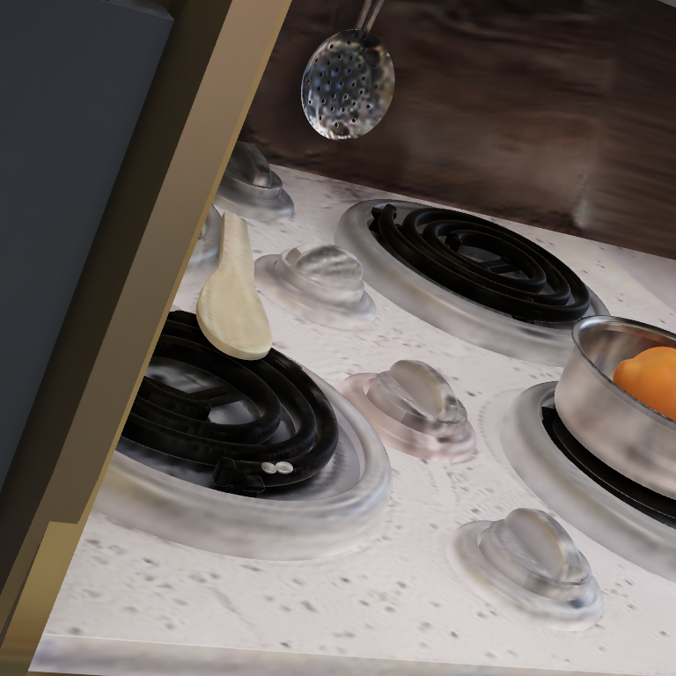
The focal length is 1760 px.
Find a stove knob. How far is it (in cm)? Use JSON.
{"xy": [564, 571], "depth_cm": 54.5}
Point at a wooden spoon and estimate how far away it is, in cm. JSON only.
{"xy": [234, 319], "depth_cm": 60.0}
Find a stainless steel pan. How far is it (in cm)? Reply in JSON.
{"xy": [672, 466], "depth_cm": 61.2}
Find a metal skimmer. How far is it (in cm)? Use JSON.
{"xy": [371, 96], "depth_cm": 83.2}
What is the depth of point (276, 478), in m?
0.52
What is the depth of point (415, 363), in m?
0.63
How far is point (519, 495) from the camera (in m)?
0.62
